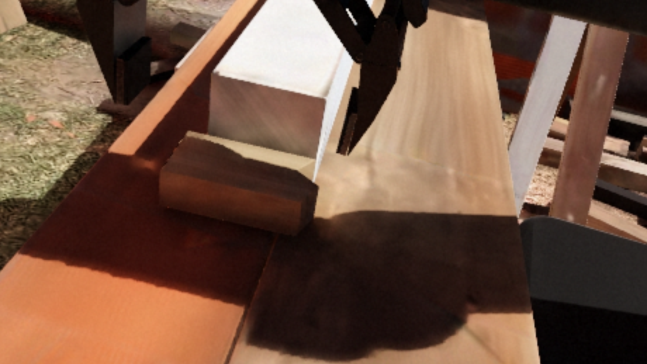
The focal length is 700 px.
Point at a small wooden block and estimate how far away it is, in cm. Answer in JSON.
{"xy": [274, 183], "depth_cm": 32.2}
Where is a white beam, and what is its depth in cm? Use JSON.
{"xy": [307, 63], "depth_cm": 35.9}
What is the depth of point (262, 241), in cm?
32.0
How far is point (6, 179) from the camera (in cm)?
144.9
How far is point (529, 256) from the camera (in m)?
1.125
